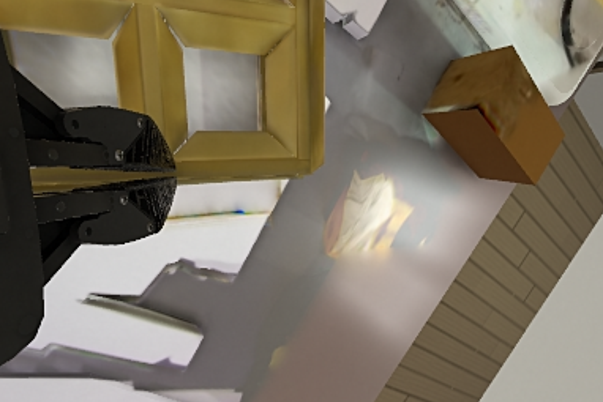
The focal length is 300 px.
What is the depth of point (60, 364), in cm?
33.6
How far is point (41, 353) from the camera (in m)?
0.33
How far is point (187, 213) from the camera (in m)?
0.32
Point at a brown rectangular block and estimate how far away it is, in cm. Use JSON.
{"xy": [501, 95], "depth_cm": 35.3}
